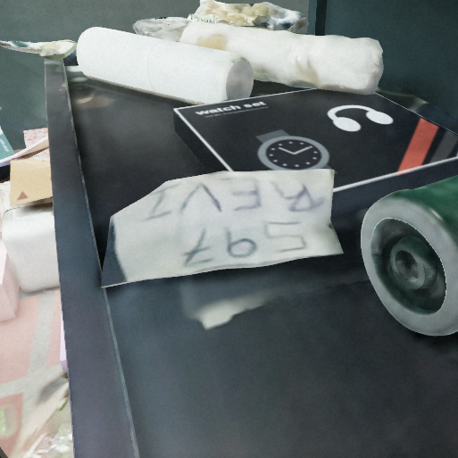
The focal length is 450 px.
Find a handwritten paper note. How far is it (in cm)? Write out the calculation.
Position in the image: (296, 204)
Edges: (108, 236), (331, 206)
Apparent size = √((331 − 108)² + (236 − 206)²) = 225 px
Real size ≈ 14.2 cm
Depth = focal length × real size / apparent size = 450 × 14.2 / 225 = 28.4 cm
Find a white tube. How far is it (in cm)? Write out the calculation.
Position in the image: (125, 60)
Edges: (121, 87), (132, 34)
Apparent size = √((132 − 121)² + (87 − 34)²) = 54 px
Real size ≈ 6.6 cm
Depth = focal length × real size / apparent size = 450 × 6.6 / 54 = 55.0 cm
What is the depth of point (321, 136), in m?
0.419
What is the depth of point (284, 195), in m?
0.310
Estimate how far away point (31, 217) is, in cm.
111.1
